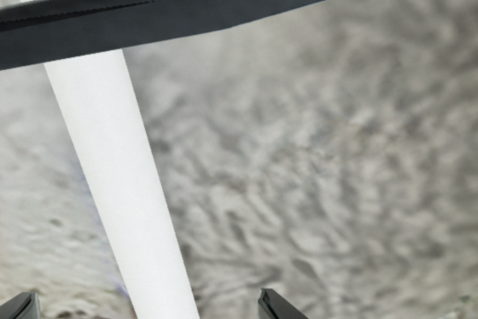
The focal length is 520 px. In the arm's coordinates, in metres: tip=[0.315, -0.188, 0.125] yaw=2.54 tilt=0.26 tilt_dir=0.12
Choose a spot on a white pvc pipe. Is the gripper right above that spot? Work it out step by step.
White pvc pipe: at (137, 241)
Going straight down, the gripper lands at: (207, 130)
Offset right in the picture ~ -0.023 m
Offset up in the picture ~ -0.034 m
Picture right, in the arm's axes = (cos(yaw), sin(yaw)) = (cos(2.54), sin(2.54)) = (-0.824, 0.566)
Picture up, in the arm's axes = (-sin(yaw), cos(yaw)) = (-0.566, -0.824)
Move = offset right * picture right + offset up * picture up = -0.023 * (-0.824, 0.566) + (-0.034) * (-0.566, -0.824) = (0.038, 0.015) m
Target = tip + move = (0.315, -0.188) + (0.038, 0.015) = (0.353, -0.173) m
Distance to move = sqrt(0.038**2 + 0.015**2) = 0.041 m
Lined up (within 0.02 m)? 0.041 >= 0.02, so no
